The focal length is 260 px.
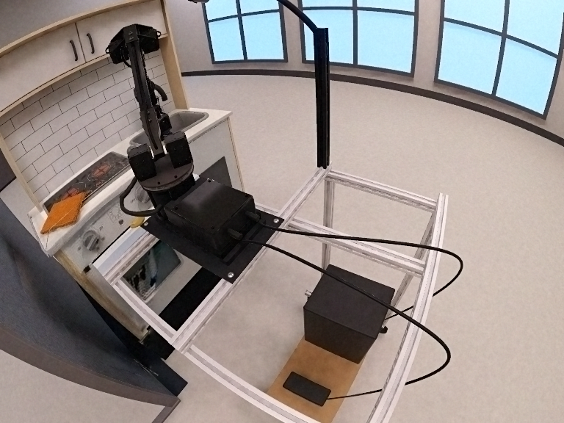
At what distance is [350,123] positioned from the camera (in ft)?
7.173

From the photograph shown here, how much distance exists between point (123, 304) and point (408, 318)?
2.326 feet

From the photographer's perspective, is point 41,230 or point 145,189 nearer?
point 145,189

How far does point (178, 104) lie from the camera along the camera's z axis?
0.860 metres

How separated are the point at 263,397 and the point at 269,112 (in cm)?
255.2

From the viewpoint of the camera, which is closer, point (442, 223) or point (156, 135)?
point (156, 135)

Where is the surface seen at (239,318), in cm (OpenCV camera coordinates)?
(-16.9, 42.7, 98.2)

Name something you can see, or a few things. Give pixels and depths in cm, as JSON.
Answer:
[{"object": "cupboard door", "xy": [28, 59], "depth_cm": 33.9}]

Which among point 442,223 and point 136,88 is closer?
point 136,88

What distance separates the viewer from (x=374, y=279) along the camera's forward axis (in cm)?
105.6

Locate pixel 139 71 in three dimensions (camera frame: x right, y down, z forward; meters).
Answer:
(-0.243, -0.238, 0.357)

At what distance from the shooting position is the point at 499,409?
1.738ft

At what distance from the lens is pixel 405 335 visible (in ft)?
0.911

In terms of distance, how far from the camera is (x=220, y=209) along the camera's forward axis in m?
0.365

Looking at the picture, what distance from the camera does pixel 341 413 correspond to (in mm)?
674

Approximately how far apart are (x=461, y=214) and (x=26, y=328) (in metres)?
1.823

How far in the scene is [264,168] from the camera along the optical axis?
1.745 metres

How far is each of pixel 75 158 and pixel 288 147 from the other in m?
1.519
